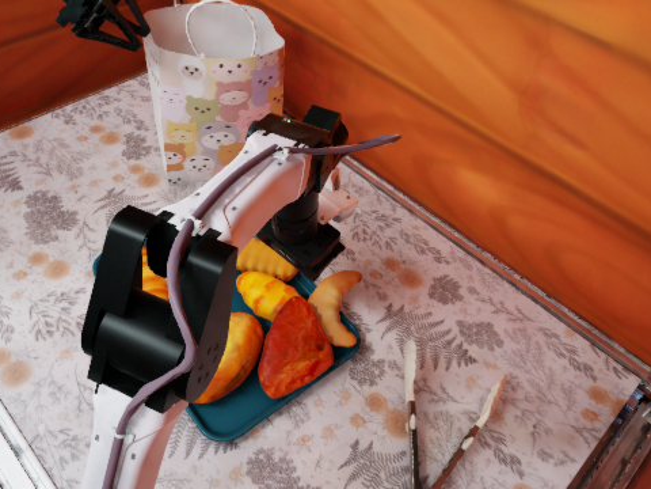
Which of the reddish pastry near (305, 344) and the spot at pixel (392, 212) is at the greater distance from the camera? spot at pixel (392, 212)
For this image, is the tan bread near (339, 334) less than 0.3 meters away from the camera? No
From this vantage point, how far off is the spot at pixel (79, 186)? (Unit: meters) 0.993
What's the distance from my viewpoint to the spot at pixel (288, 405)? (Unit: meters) 0.771
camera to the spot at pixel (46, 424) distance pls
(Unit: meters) 0.716
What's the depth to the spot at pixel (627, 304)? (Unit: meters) 0.881
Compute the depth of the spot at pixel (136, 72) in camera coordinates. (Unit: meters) 1.305
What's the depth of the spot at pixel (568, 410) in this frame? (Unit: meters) 0.815
